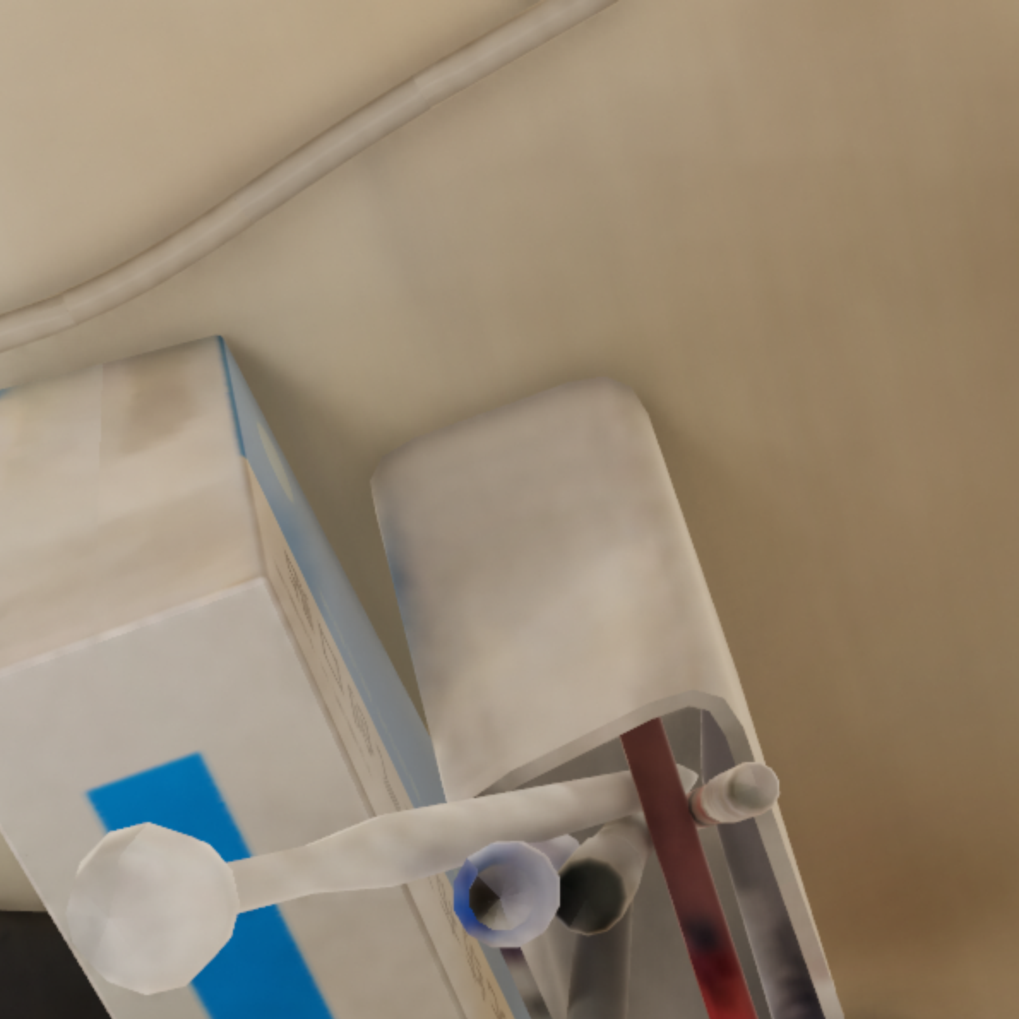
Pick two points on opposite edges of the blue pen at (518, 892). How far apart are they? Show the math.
Actual size ≈ 1.3 cm
Opposite edges: (454, 900), (559, 888)
Size in pixels = √((559 − 454)² + (900 − 888)²) = 106 px
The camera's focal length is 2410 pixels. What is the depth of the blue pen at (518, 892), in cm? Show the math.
Depth = focal length × actual size ÷ size in pixels = 2410 × 1.3 ÷ 106 = 29.6 cm
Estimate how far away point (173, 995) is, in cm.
37.6
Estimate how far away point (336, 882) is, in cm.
28.1
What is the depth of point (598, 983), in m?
0.387
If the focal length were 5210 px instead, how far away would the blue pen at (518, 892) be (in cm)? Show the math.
Depth = focal length × actual size ÷ size in pixels = 5210 × 1.3 ÷ 106 = 63.9 cm
